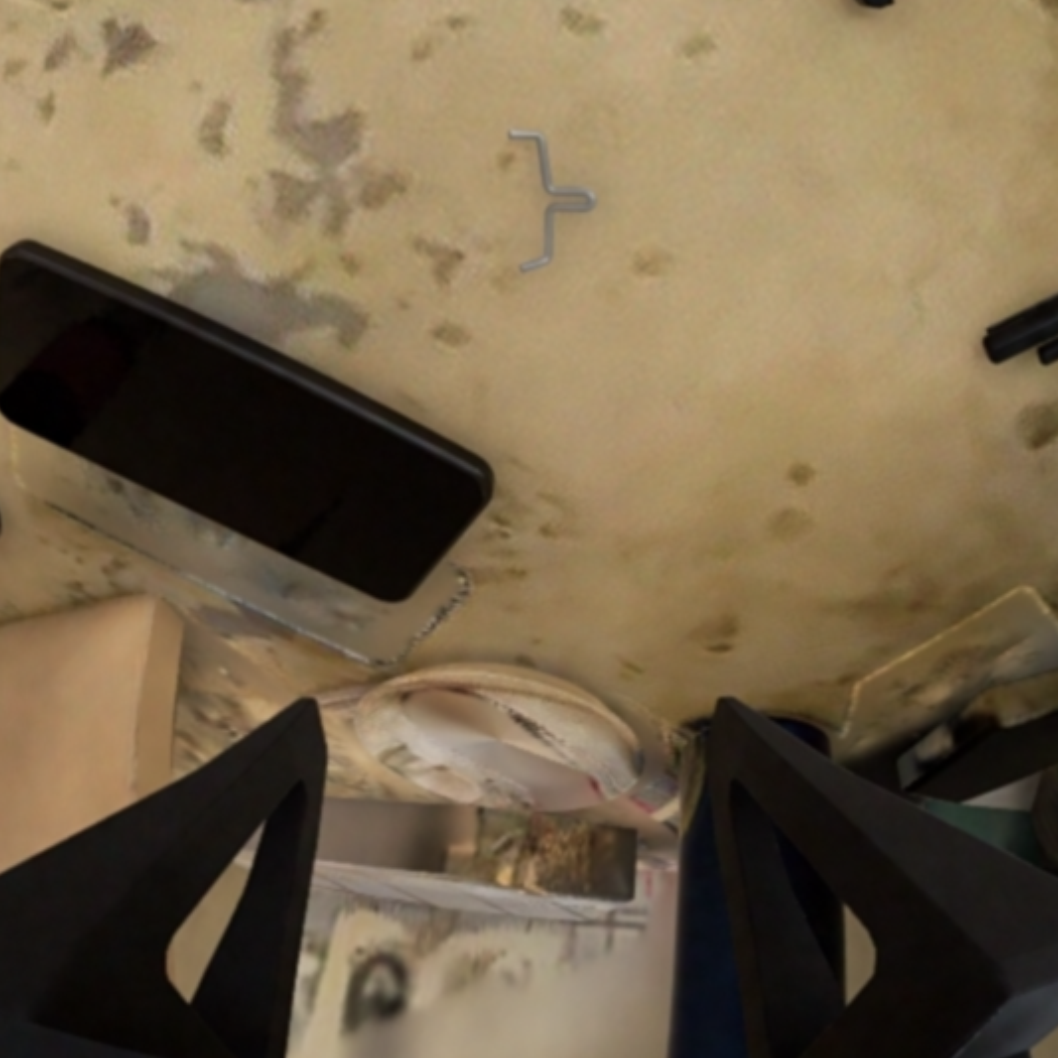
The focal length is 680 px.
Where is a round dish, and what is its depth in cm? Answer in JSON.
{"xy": [469, 743], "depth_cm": 33.9}
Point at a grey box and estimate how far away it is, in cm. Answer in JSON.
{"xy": [445, 842], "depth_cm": 40.2}
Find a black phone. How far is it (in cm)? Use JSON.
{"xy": [58, 338], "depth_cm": 16.8}
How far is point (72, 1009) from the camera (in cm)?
4.2
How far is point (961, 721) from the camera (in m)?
0.259
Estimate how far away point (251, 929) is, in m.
0.092
